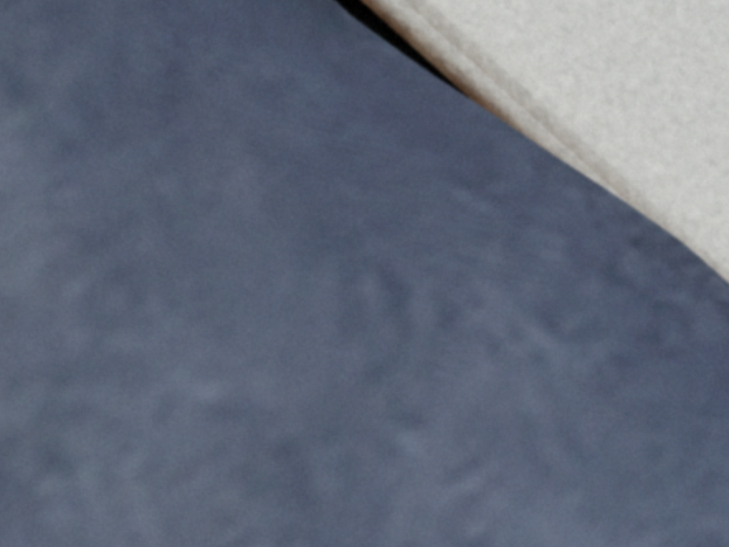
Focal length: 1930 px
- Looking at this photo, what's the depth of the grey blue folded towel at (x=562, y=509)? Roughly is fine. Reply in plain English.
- The depth is 47 cm.
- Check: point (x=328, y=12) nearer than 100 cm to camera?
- yes
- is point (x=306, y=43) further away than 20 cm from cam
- yes
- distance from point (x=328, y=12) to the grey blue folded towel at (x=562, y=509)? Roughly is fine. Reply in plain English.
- About 14 cm apart.
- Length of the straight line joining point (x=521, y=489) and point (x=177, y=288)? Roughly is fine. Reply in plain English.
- My estimate is 10 cm.
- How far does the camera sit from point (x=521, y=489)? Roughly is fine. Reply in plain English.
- About 47 cm.
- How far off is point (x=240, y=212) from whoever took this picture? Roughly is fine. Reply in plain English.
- About 47 cm.
